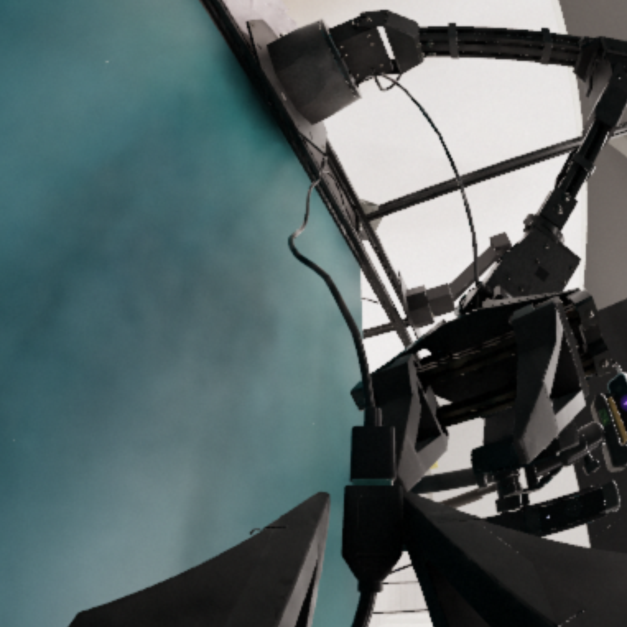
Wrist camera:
### Need the vertical delta between the gripper's pointing axis and the usb plug at pixel (372, 453) in end-effector coordinates. In centimeters, please.
1.4 centimeters up

### Estimate the distance from the camera to the usb plug at pixel (372, 453). In centimeters, please.
9.5 centimeters

